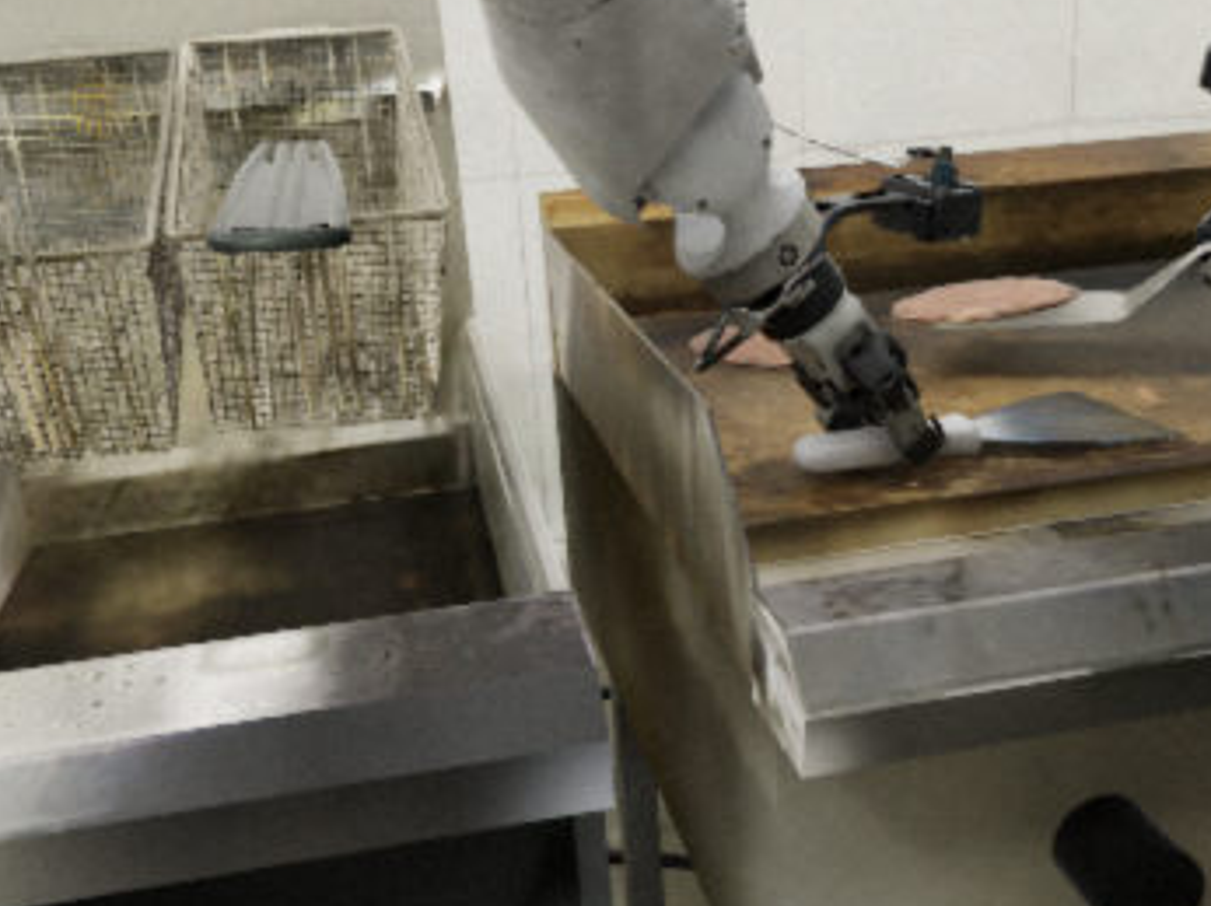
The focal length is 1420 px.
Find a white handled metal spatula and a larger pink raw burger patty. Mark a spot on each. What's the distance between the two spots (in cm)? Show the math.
White handled metal spatula: pixel (1027, 418), depth ≈ 91.8 cm
Larger pink raw burger patty: pixel (964, 302), depth ≈ 106.1 cm
Difference across the image ≈ 9.3 cm
Depth difference = 106.1 - 91.8 = 14.3 cm
Distance = √(difference across the image² + depth difference²) = √(9.3² + 14.3²) = 17.1 cm
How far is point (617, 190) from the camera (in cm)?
69.2
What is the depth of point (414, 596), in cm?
101.8
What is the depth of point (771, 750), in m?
0.699
